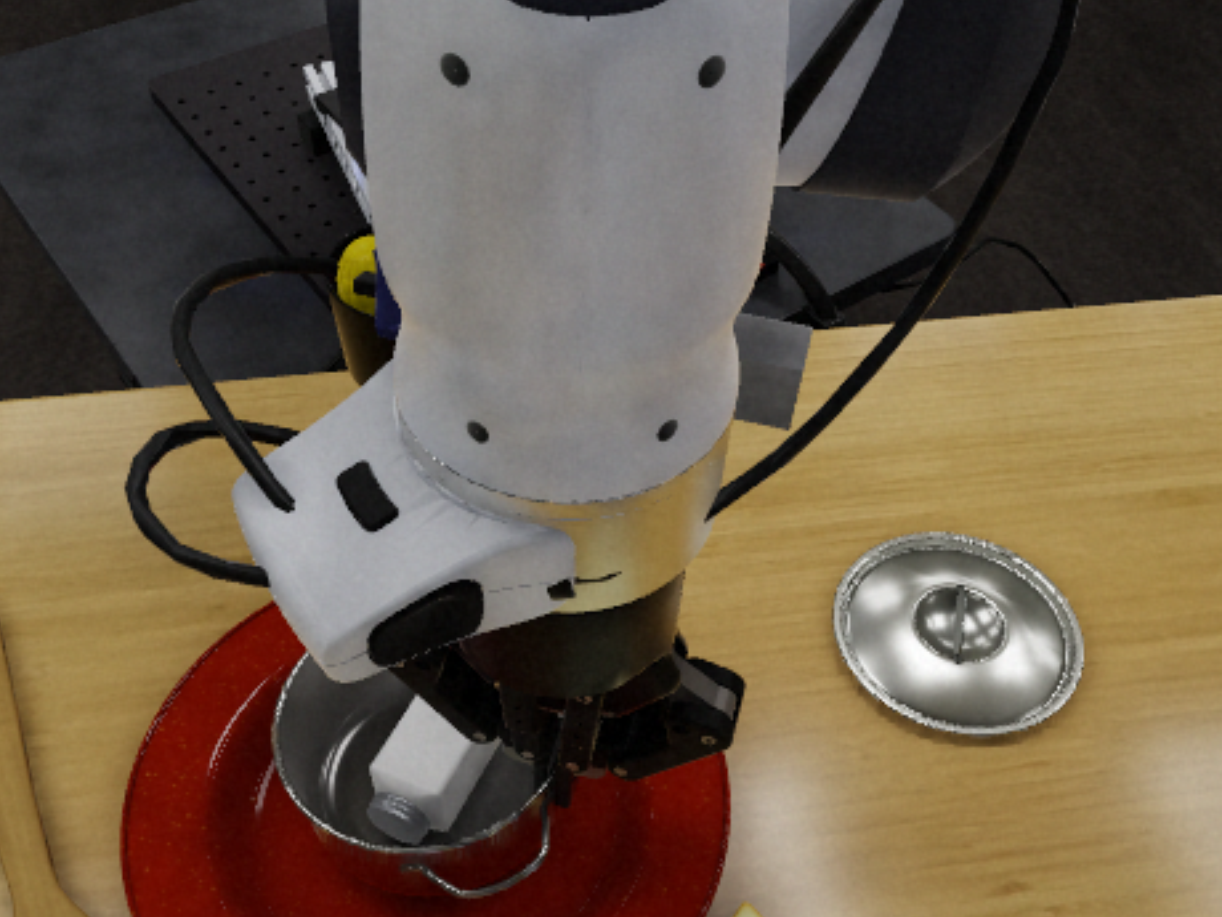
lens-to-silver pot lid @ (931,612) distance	60.8 centimeters.
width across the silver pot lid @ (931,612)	12.1 centimeters.
